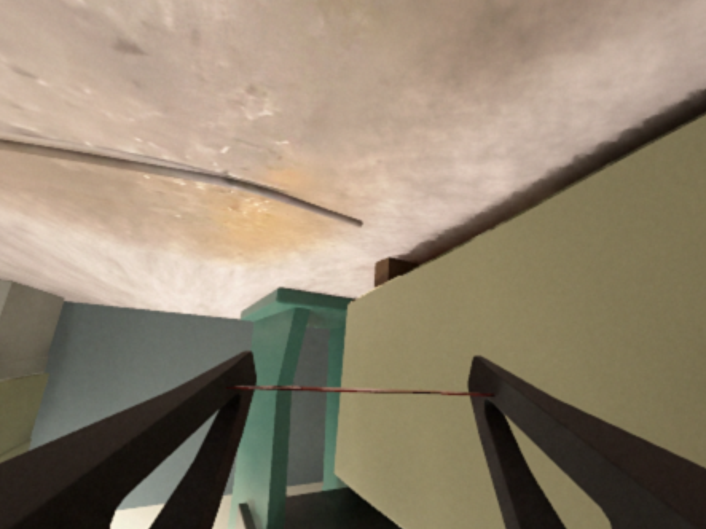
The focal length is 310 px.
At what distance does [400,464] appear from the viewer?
1.231 feet

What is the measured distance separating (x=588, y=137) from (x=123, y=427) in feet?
1.07

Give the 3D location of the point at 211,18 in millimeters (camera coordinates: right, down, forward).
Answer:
(-80, -139, 184)

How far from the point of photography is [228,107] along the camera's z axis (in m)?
0.25

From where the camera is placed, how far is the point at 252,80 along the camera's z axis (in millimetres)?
222

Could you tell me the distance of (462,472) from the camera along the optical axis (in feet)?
0.94

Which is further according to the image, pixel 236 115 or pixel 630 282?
pixel 236 115

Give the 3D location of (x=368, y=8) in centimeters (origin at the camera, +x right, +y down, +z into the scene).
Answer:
(0.9, -13.7, 17.1)

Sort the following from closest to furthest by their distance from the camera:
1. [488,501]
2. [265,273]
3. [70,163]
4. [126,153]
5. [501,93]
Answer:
[501,93] < [488,501] < [126,153] < [70,163] < [265,273]

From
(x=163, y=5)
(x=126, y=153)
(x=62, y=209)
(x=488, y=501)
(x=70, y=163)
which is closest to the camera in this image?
(x=163, y=5)

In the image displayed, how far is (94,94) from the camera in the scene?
0.25 metres

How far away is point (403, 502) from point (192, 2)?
0.49 meters

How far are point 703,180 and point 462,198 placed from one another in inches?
7.62

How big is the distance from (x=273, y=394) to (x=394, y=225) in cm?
82.6

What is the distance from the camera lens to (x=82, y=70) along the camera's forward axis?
228 millimetres

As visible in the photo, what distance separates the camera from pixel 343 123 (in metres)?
0.25

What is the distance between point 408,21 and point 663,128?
0.21 metres

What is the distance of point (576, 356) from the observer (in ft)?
0.71

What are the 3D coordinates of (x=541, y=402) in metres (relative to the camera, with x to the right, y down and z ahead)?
(0.045, 0.033, 0.069)

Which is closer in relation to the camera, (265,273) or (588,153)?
(588,153)

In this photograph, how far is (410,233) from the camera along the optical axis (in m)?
0.46

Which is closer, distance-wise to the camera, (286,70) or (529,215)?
(286,70)

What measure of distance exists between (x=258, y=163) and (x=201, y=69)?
0.10 m
